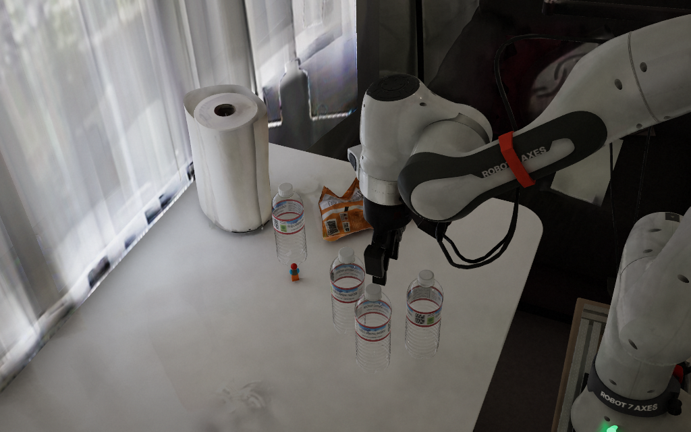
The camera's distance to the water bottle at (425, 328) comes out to 1.33 m.
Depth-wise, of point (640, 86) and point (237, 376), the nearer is point (640, 86).
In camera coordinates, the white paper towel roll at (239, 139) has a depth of 1.49 m.
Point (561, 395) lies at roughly 1.38 m from the camera.
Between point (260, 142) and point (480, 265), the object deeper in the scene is point (260, 142).
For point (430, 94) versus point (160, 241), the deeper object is point (160, 241).
